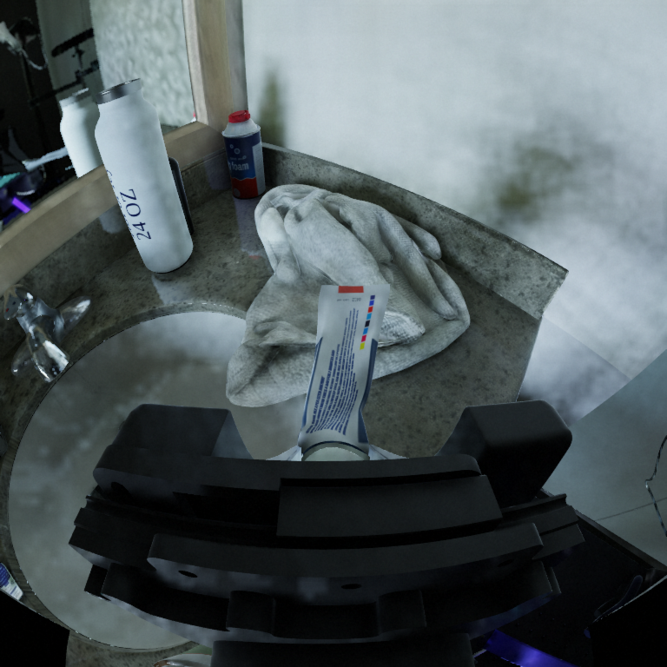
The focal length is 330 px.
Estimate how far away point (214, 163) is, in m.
0.475
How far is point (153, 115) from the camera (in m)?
0.248
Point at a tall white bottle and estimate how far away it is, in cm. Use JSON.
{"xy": [154, 222], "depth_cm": 32.6}
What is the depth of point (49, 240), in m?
0.305
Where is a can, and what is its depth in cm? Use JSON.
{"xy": [252, 177], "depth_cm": 48.4}
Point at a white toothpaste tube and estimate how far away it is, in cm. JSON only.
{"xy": [344, 422], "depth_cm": 15.6}
